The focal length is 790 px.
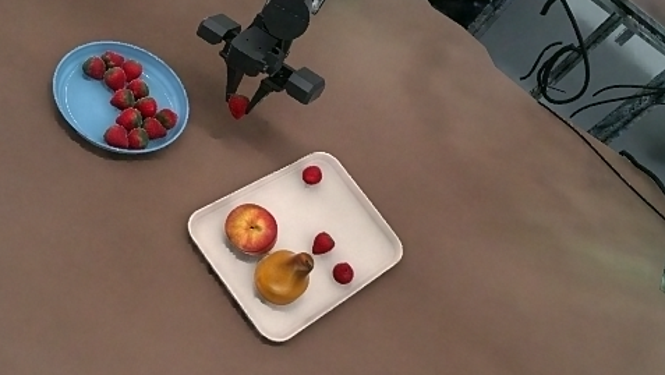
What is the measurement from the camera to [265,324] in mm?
1077

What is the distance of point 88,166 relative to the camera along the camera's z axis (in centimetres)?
108.5

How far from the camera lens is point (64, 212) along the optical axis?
1033 millimetres

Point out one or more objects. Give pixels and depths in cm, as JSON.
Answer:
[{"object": "apple", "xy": [244, 227], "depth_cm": 108.5}]

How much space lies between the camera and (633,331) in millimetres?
1407

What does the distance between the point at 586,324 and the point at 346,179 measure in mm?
488

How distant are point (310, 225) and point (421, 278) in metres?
0.201

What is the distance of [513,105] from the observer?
159.0 centimetres

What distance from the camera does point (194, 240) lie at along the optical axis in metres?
1.076

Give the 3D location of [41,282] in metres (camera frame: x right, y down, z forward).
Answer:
(-0.364, 0.118, 0.969)

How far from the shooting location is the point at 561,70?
224.6cm

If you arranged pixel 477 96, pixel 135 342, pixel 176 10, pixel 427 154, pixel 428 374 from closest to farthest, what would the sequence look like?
pixel 135 342, pixel 428 374, pixel 176 10, pixel 427 154, pixel 477 96

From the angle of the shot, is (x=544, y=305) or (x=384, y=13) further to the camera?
(x=384, y=13)

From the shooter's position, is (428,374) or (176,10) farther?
(176,10)

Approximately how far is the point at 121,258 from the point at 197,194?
15.9 centimetres

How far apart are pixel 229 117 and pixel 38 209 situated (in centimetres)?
34.6

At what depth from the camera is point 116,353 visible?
38.04 inches

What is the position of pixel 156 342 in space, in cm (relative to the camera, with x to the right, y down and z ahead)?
(-22.5, 19.8, 99.8)
